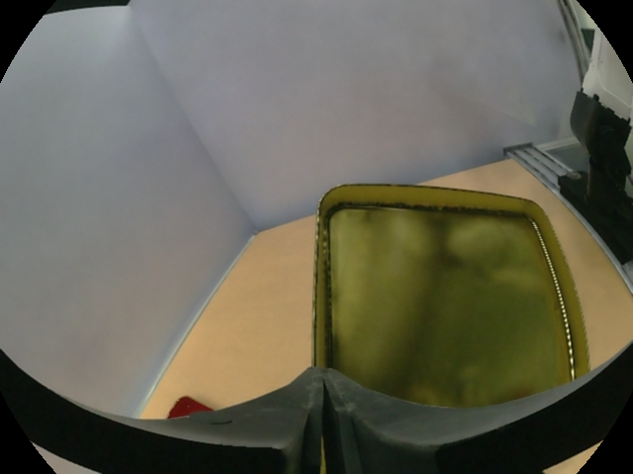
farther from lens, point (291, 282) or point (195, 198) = point (195, 198)
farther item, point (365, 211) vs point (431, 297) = point (365, 211)
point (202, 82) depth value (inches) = 20.1
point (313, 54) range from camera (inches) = 16.9
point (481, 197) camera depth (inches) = 5.3
